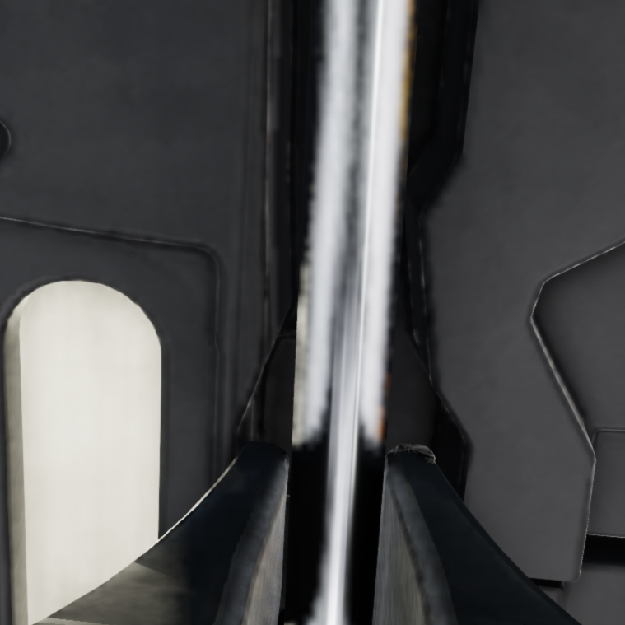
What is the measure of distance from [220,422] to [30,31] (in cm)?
5.6

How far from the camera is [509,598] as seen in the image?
0.082m

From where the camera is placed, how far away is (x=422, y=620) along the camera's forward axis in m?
0.082

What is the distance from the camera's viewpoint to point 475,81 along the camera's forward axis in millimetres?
113

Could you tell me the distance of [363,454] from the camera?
0.355 ft

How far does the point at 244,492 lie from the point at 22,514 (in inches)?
2.20

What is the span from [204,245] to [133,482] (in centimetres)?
6.5

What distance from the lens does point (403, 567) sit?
97 millimetres

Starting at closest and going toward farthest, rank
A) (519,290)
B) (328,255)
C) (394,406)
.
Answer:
1. (328,255)
2. (519,290)
3. (394,406)

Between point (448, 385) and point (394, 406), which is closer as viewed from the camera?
point (448, 385)

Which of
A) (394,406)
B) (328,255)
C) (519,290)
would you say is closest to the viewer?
(328,255)

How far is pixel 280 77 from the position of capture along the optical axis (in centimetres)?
12.3

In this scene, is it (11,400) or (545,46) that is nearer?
(545,46)

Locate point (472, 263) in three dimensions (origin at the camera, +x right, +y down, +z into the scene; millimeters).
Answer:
(21, -6, 121)

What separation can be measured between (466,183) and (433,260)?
1.1 centimetres

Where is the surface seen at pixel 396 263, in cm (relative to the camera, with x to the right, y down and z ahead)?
(0.9, -0.5, 10.3)

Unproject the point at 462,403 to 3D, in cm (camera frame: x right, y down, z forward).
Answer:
(2.0, 1.2, 12.7)

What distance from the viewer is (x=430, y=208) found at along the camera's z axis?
11.9 cm

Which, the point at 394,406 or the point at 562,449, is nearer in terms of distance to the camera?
the point at 562,449

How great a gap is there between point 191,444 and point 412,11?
67 mm

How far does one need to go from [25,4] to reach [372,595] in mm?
84

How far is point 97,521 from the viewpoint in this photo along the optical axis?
0.169 metres

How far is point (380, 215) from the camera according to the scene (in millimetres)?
99
